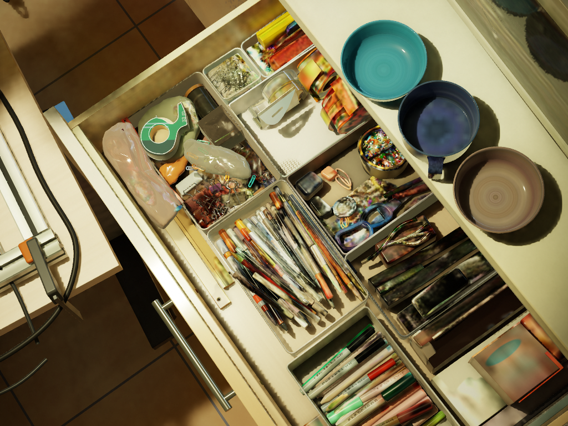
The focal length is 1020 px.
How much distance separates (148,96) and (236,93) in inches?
5.40

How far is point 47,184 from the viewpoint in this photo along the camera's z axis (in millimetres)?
1582

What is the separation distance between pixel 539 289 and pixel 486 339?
0.209 meters

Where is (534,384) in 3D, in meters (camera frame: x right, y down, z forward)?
(0.343, 0.235, 1.397)

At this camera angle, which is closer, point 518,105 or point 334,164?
point 518,105

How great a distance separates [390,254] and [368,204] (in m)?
0.095

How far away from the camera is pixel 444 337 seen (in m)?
1.455

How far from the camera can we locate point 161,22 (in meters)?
2.507

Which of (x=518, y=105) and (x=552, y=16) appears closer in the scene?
(x=552, y=16)

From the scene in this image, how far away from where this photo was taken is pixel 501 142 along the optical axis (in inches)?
54.49

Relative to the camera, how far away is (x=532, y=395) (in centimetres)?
144.1

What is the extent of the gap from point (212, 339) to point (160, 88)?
0.425 meters

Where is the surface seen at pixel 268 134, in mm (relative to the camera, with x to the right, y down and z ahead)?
(-25, -125, 1629)

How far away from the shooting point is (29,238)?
4.970ft

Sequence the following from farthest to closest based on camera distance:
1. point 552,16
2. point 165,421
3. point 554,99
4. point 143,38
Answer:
point 143,38, point 165,421, point 554,99, point 552,16

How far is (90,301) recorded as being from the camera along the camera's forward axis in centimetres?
233.6

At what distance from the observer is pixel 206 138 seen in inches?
63.59

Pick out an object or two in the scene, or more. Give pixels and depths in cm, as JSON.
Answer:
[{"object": "pouch", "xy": [118, 140], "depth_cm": 156.3}, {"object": "dark blue bowl", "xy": [444, 122], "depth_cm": 139.4}, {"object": "loose pen", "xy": [297, 221], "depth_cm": 154.1}, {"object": "pink bowl", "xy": [506, 197], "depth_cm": 135.9}, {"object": "light blue bowl", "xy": [375, 53], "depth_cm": 142.9}]
